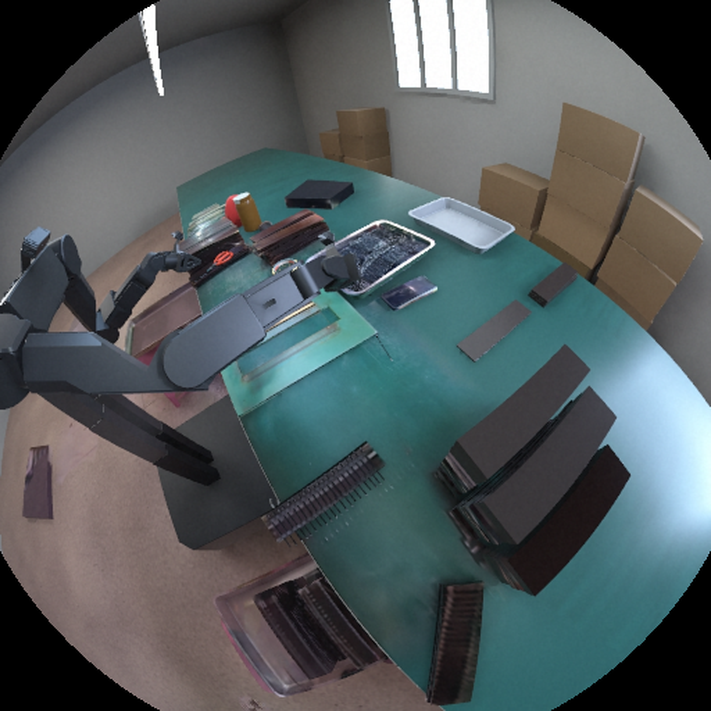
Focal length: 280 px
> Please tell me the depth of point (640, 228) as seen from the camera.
About 87.9 centimetres
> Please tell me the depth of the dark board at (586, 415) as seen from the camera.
About 31.1 centimetres
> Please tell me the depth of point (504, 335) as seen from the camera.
About 64.8 centimetres
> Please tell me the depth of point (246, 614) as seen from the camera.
About 53.3 centimetres
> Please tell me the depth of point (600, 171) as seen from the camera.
About 91.8 centimetres
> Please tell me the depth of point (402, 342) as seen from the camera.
About 68.1 centimetres
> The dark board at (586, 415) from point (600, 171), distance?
About 170.0 centimetres
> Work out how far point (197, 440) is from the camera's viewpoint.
About 113.6 centimetres
